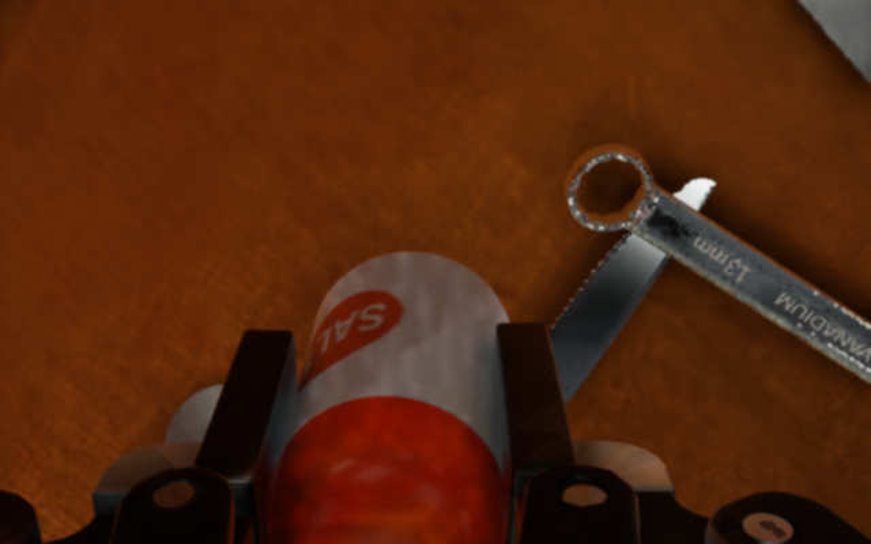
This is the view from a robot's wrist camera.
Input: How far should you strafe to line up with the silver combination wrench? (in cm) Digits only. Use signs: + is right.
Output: 7.0
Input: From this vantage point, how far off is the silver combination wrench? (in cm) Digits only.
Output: 21.2
